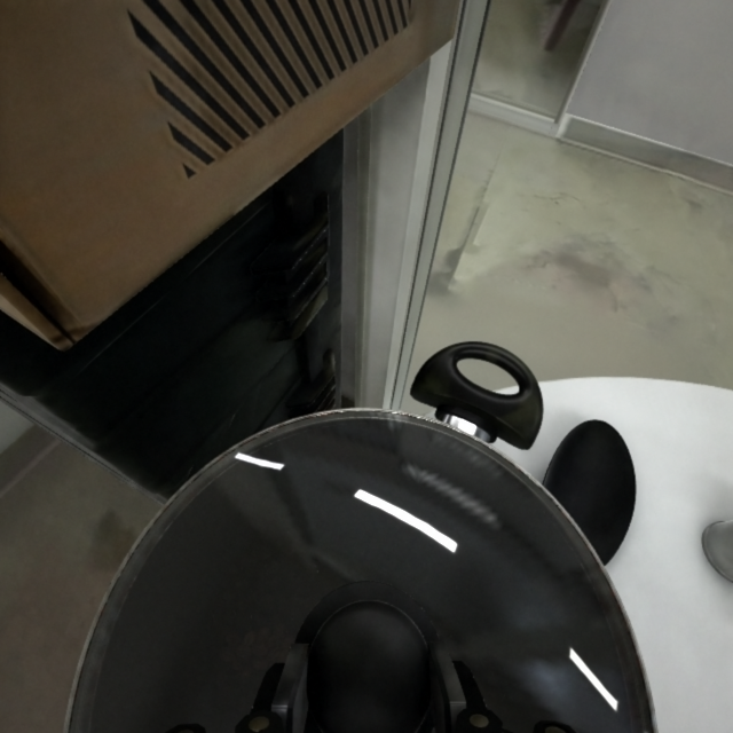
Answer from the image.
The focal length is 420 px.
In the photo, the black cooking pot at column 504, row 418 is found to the right of the gripper.
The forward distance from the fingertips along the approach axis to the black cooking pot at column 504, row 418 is 8.4 centimeters.
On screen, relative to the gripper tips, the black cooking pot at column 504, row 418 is higher.
